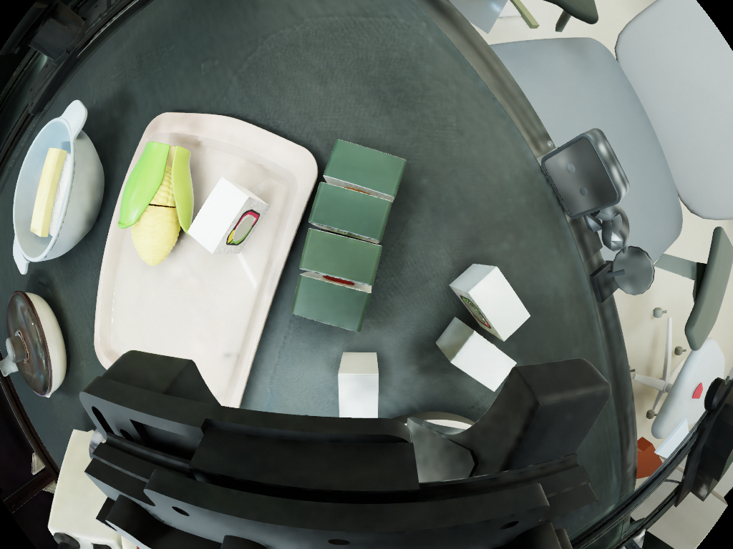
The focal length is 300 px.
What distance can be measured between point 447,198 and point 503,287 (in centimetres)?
6.8

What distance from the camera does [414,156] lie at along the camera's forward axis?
176 mm

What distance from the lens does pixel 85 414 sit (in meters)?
0.193

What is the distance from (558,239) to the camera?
0.592ft

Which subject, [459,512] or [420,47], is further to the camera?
[420,47]

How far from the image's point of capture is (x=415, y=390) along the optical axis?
188 millimetres

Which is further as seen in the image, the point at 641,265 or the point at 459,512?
the point at 641,265

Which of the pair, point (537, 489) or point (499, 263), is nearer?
point (537, 489)

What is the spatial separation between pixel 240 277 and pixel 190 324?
0.055 metres

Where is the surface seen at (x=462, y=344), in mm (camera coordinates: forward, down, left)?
(149, 37, -51)

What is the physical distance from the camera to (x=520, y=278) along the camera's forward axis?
18.2 cm

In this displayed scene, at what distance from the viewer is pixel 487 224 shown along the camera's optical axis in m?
0.180

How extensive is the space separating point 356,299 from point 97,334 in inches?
8.94

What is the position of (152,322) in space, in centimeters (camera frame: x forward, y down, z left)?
(18.2, 3.7, 16.2)

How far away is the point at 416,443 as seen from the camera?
0.118m

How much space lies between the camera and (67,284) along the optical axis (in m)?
0.182

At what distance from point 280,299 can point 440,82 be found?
18.4 centimetres
